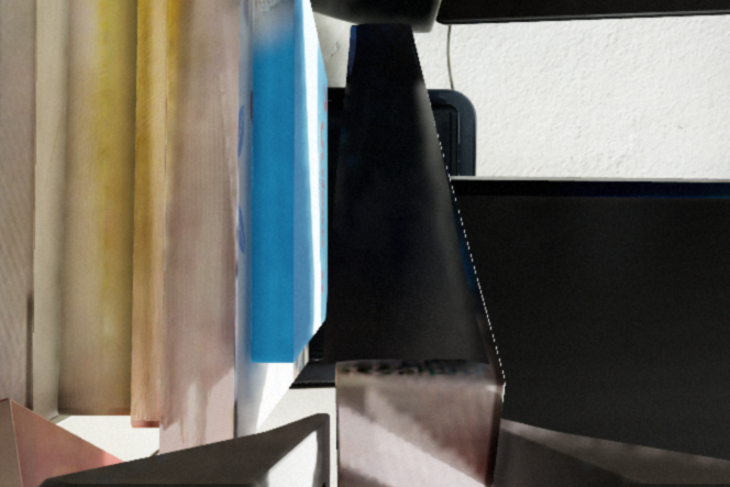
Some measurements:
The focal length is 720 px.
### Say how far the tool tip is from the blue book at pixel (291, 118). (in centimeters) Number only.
15.3

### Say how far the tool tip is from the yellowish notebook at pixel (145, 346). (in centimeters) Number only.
12.4

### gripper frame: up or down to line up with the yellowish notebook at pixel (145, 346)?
down

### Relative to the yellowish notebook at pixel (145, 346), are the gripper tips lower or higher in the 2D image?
lower

